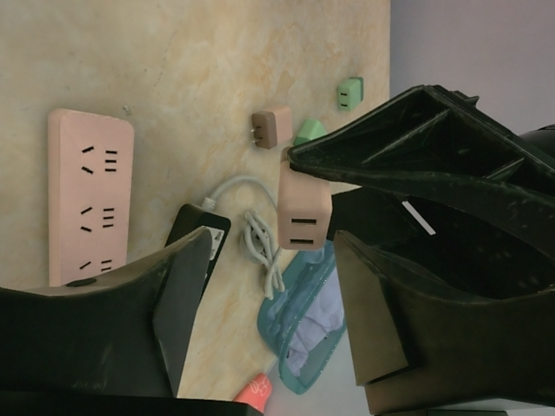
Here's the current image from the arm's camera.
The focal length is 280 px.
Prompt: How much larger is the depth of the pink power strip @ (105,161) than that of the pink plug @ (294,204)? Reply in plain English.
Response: Depth difference is 6.8 cm.

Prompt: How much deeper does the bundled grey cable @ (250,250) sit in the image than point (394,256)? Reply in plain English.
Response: Something like 18.2 cm.

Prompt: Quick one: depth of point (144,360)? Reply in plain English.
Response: 8.6 cm from the camera.

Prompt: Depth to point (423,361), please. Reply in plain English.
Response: About 6.5 cm.

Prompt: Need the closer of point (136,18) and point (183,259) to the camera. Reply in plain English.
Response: Point (183,259) is the nearer one.

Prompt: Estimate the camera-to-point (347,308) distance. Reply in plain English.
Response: Estimated at 12.3 cm.

